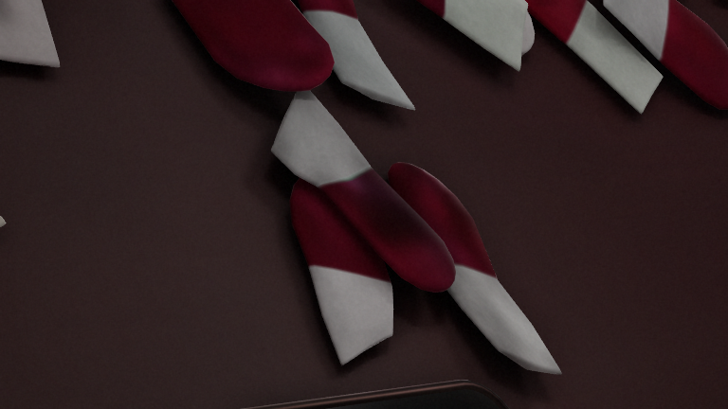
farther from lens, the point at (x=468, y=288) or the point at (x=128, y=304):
The point at (x=468, y=288).
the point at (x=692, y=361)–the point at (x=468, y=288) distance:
0.073 metres.
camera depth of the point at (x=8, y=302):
0.358 metres.
